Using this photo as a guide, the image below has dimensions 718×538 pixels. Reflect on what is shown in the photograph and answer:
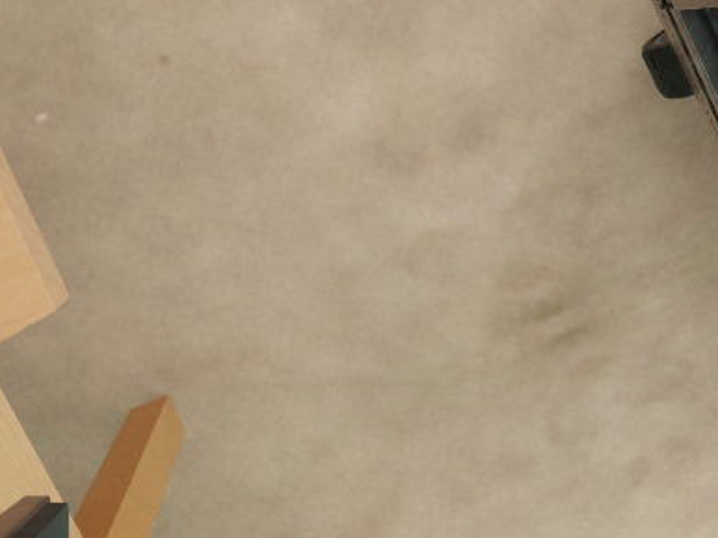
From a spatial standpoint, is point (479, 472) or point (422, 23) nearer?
point (422, 23)

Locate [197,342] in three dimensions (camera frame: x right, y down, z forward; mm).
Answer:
(-152, 69, 1014)

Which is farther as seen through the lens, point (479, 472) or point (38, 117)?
point (479, 472)

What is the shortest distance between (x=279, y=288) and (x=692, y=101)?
412 millimetres

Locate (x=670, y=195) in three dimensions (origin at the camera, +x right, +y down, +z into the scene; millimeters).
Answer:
(285, -67, 1000)

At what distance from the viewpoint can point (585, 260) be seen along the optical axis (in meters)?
1.009

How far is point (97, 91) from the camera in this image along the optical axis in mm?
966

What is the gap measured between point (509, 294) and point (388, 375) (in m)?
0.137

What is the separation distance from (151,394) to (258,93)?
0.302 m

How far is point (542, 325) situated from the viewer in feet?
3.347

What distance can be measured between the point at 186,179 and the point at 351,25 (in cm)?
20.4

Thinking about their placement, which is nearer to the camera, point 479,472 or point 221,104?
point 221,104

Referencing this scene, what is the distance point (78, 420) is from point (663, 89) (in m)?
0.607

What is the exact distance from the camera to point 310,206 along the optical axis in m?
0.992

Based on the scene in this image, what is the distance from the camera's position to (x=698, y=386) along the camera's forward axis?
103.6 centimetres

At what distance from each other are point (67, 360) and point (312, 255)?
25.3 centimetres

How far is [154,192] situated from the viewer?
0.985 metres

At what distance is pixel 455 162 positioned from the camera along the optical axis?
0.988 metres

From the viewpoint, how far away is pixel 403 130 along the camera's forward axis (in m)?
0.981

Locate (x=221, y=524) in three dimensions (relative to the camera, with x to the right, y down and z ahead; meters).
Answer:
(-0.134, 0.249, 1.050)

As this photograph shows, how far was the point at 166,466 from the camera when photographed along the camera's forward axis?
924 millimetres
